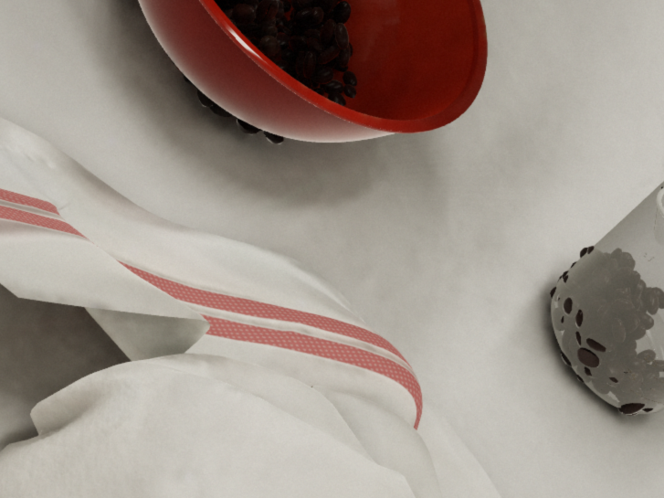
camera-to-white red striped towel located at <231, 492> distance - 98.1 centimetres
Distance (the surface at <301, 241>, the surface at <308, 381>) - 10.4 centimetres
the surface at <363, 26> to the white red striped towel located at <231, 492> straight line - 30.8 centimetres
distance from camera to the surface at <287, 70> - 120.1 centimetres
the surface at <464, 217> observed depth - 124.1 centimetres
